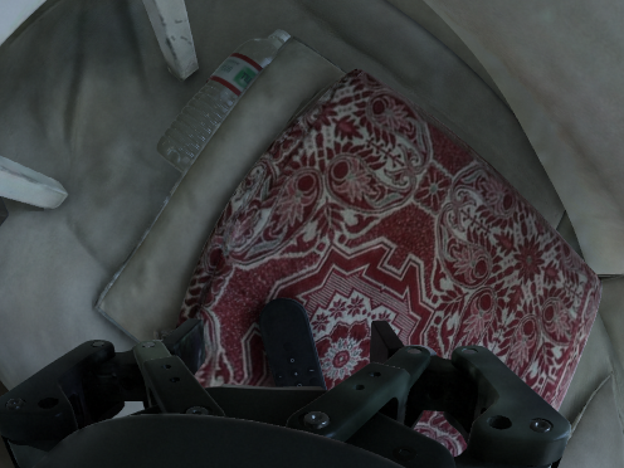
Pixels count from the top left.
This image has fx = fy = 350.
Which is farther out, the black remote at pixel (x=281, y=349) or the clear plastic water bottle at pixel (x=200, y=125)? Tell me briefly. Probably the clear plastic water bottle.
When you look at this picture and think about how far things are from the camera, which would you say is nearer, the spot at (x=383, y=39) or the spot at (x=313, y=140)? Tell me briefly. The nearer one is the spot at (x=313, y=140).
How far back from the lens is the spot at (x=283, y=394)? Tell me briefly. Close to 3.4 inches.
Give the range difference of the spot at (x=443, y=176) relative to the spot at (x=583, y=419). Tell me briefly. My estimate is -4.3 inches.
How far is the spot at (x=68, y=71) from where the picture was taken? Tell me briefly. Around 14.1 inches.
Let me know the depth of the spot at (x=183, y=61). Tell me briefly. Looks like 13.8 inches.
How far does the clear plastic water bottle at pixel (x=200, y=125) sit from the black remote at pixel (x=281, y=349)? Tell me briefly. Looks like 8.9 inches.
